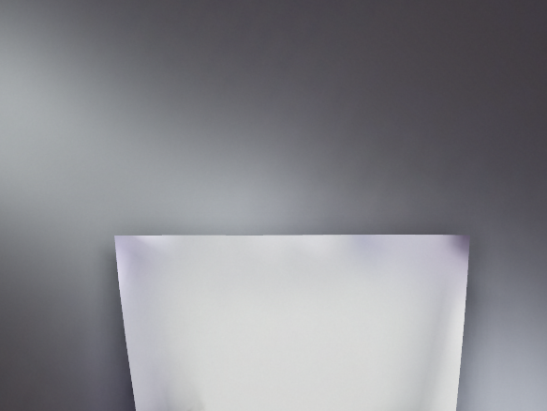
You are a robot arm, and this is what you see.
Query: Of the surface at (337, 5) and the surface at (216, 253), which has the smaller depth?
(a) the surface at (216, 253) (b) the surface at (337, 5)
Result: (a)
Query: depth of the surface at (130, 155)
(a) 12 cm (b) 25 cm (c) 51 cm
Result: (a)
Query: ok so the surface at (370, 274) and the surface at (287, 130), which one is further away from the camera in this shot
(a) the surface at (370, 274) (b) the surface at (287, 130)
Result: (b)
